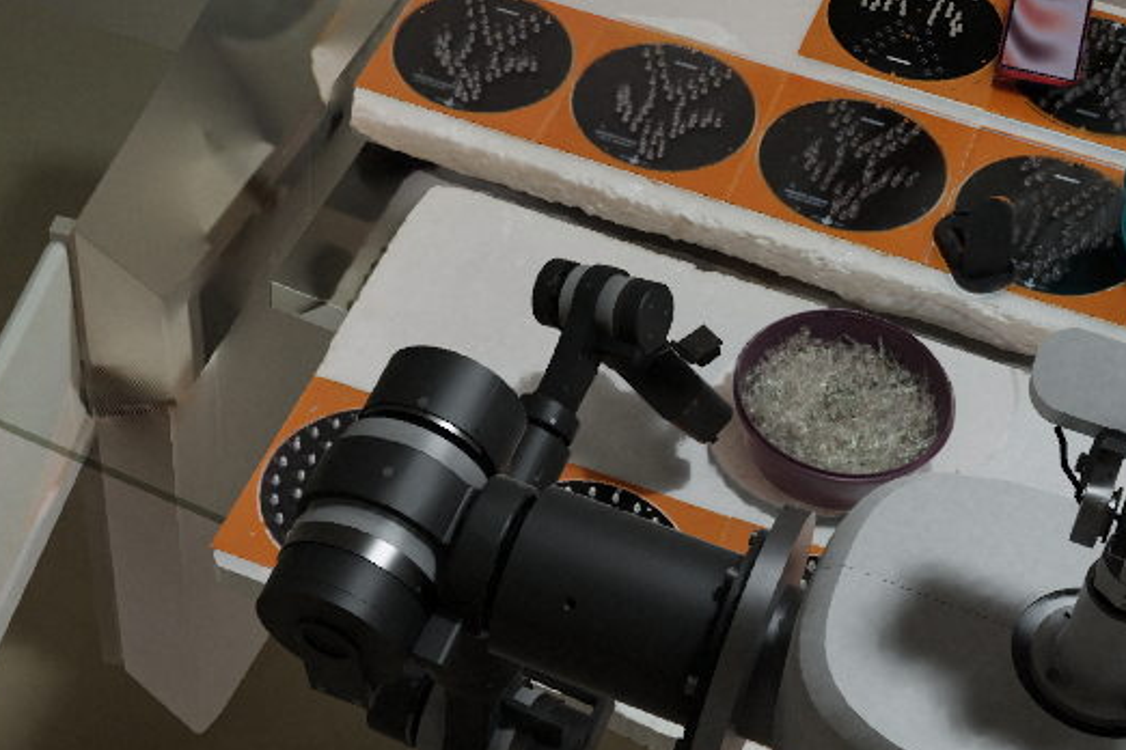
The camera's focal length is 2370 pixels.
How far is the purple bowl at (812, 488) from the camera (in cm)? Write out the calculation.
True size ≈ 19.1 cm
Edges: (748, 452), (929, 350)
Size in the image = √((929 - 748)² + (452 - 350)²) = 208 px
Distance from the camera = focal length × true size / size in the image = 2370 × 19.1 / 208 = 217.6 cm
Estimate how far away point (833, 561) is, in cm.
125.9
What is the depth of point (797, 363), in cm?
211.8
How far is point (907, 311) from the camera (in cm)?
228.0
